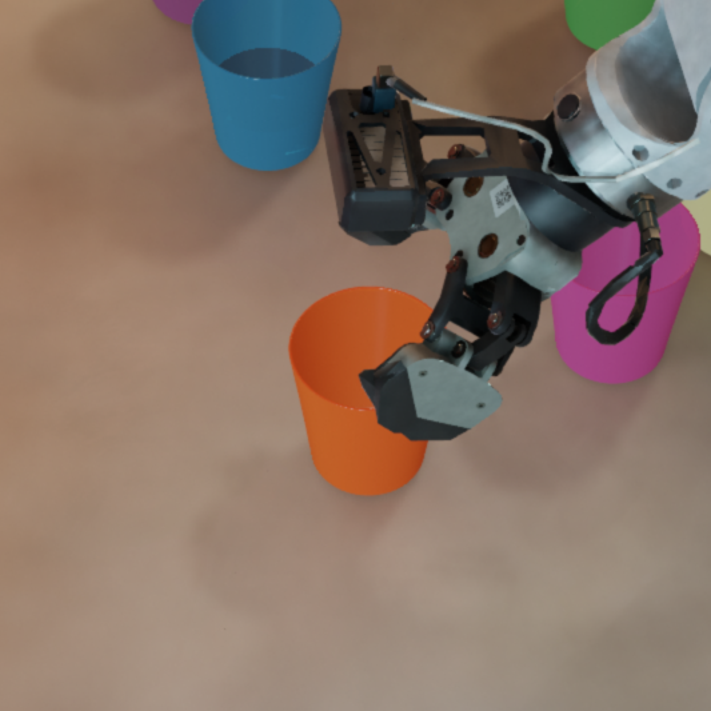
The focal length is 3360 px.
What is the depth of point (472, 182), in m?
1.577
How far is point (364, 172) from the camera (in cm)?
148.1
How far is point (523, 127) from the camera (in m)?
1.477
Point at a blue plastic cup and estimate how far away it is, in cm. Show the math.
Position in the image: (284, 47)
Endpoints: (205, 86), (336, 55)
Size in the image = √((336 − 205)² + (86 − 55)²) = 135 px
Real size ≈ 7.2 cm
Distance from the camera = focal length × real size / size in the image = 3360 × 7.2 / 135 = 179.2 cm
